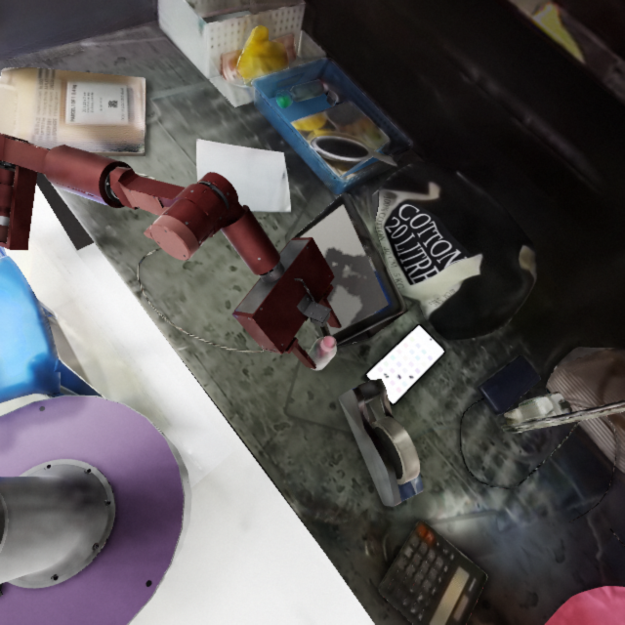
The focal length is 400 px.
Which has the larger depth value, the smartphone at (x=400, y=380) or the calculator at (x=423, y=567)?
smartphone
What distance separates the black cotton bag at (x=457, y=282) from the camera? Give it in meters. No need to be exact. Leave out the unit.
0.75
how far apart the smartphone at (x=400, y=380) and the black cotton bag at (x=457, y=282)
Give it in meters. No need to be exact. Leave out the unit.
0.21
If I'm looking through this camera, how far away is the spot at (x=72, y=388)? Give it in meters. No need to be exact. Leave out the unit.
1.02
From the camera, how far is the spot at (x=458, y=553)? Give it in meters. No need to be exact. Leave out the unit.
0.64
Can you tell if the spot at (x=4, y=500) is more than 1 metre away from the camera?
no
